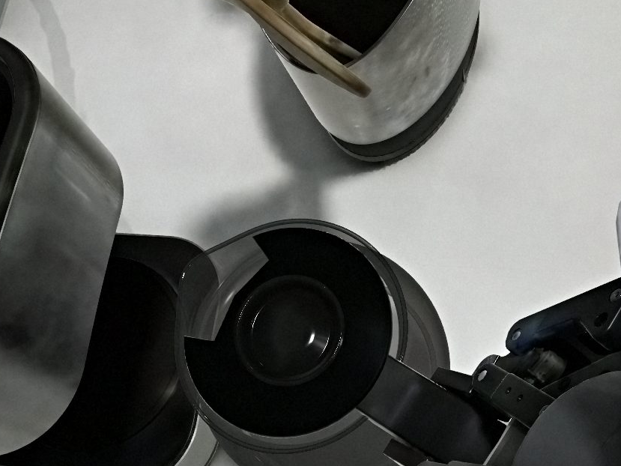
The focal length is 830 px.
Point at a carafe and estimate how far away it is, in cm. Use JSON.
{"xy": [297, 305], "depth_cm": 35.2}
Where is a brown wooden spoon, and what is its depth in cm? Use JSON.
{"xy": [321, 61], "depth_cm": 24.0}
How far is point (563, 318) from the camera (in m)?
0.284
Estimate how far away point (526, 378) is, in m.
0.303
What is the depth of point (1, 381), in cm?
27.5
